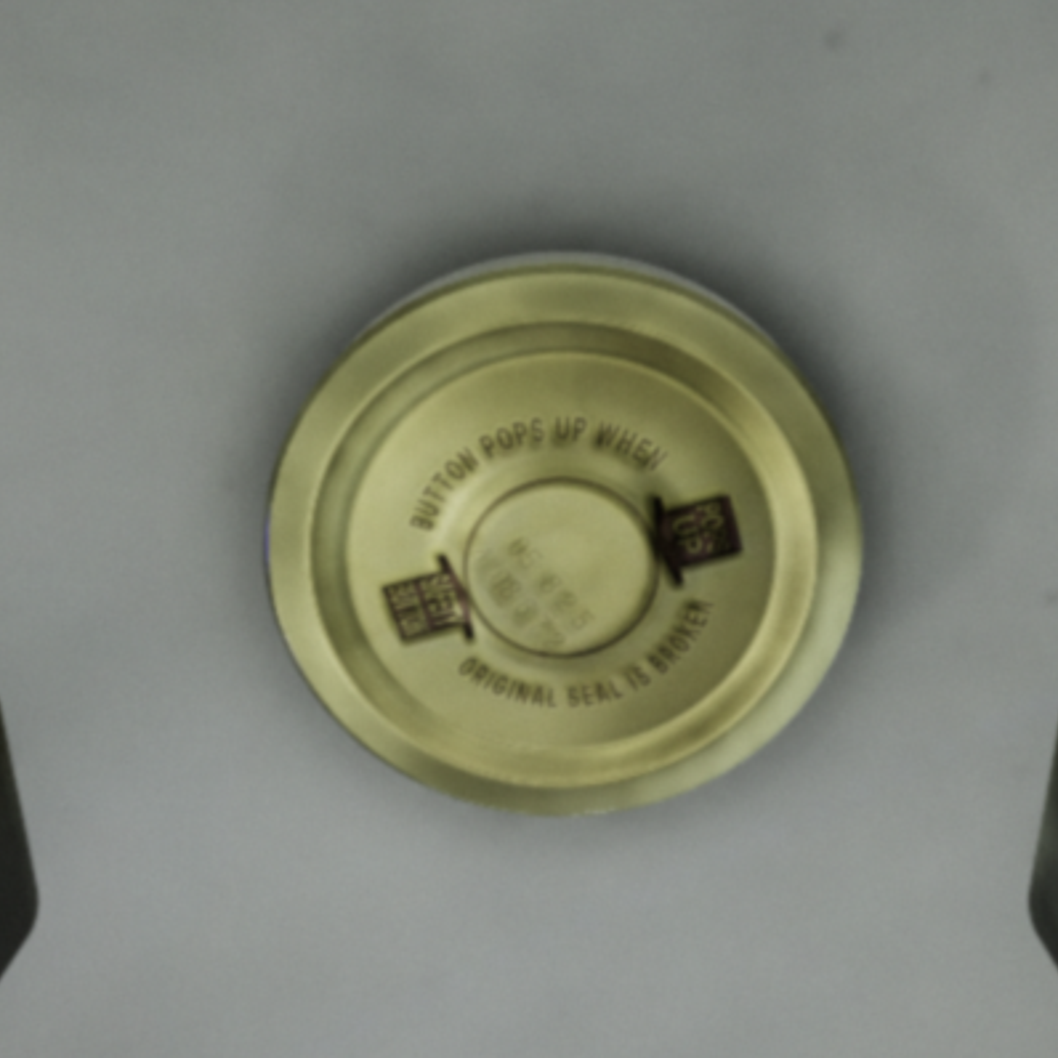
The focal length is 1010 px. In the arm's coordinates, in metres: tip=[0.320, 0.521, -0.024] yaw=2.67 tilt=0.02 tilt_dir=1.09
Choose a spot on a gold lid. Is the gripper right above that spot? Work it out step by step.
Gold lid: pixel (604, 509)
Where the gripper would land: (540, 602)
Error right in the picture ≈ 0.008 m
Error up in the picture ≈ 0.012 m
Picture right, in the arm's axes = (cos(yaw), sin(yaw)) = (cos(2.67), sin(2.67)) = (-0.891, 0.454)
Picture up, in the arm's axes = (-sin(yaw), cos(yaw)) = (-0.454, -0.891)
Move = error right × picture right + error up × picture up = 0.008 × (-0.891, 0.454) + 0.012 × (-0.454, -0.891) = (-0.013, -0.007) m
New position = tip + move = (0.320, 0.521) + (-0.013, -0.007) = (0.307, 0.514) m
Length of the move = √((-0.013)² + (-0.007)²) = 0.015 m
Lined up (within 0.02 m)? 0.015 < 0.02, so yes
